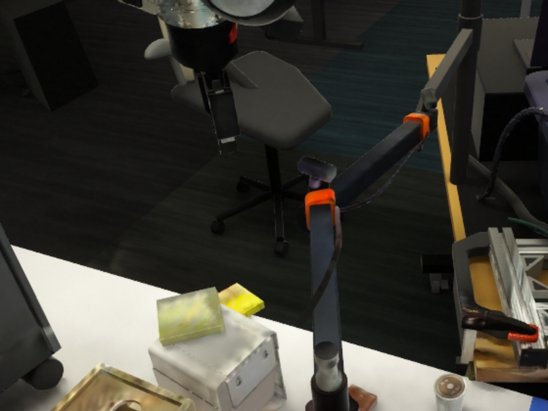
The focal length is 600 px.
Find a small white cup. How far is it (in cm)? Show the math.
Position in the image: (452, 395)
Opposite edges: (435, 396), (463, 396)
Span in pixels = 463 - 435 = 28 px
Physical span: about 3.7 cm
Distance = focal length * physical span / span in pixels = 600 * 3.7 / 28 = 79.3 cm
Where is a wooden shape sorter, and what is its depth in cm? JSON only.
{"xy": [99, 403], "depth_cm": 68.8}
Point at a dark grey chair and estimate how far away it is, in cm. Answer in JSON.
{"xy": [289, 118], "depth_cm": 203.2}
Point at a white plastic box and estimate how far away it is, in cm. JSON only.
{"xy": [211, 363], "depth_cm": 72.3}
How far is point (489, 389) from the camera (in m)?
0.846
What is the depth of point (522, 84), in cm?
119.9
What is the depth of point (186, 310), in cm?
78.4
